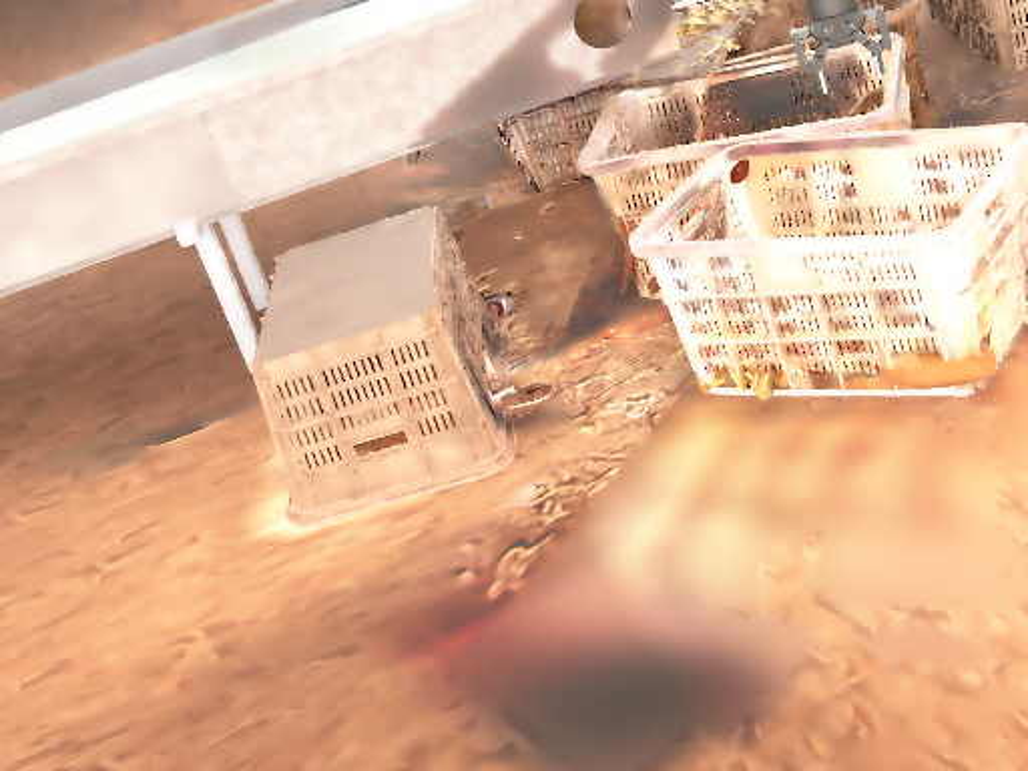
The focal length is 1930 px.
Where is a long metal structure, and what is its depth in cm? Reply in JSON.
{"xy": [320, 131], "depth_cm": 333.9}
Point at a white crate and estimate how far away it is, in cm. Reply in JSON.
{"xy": [962, 266], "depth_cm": 263.9}
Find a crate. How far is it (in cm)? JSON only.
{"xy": [322, 296], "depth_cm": 309.4}
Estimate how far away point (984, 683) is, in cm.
218.0
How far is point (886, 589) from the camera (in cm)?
239.5
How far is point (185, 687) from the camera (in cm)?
271.2
